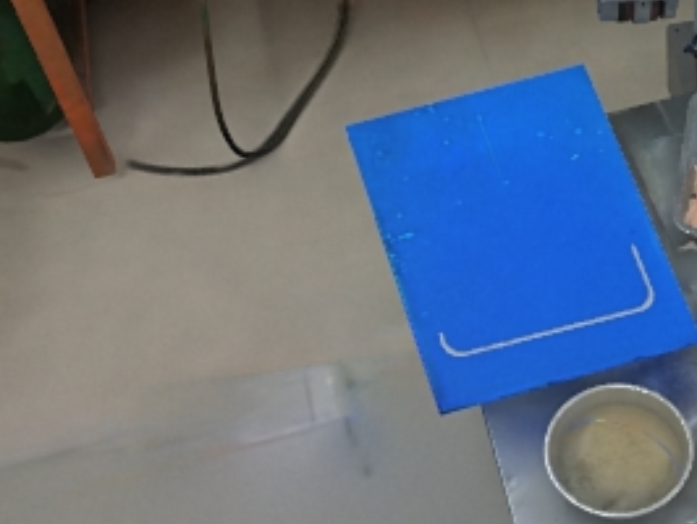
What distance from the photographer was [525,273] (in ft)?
8.044

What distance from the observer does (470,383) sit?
7.725ft

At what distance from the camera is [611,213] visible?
8.175 feet

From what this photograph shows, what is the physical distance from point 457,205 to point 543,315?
0.847 ft

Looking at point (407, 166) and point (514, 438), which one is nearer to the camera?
point (514, 438)

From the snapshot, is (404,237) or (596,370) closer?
(596,370)

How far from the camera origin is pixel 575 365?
2.344 metres

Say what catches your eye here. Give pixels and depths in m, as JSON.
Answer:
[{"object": "blue board", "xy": [520, 197], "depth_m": 2.538}, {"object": "metal bowl", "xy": [611, 462], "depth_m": 2.304}]

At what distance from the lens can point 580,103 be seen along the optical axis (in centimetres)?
263.2

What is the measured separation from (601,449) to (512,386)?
0.161m

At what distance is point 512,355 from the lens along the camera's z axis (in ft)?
7.781

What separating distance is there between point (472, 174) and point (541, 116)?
6.44 inches

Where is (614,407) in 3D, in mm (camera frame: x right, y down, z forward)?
(401, 220, 2356)

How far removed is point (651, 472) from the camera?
228.3cm

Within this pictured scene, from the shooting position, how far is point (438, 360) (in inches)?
93.95

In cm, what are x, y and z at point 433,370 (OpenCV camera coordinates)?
(12.9, 16.4, 237.7)

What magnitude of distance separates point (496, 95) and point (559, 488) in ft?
2.423
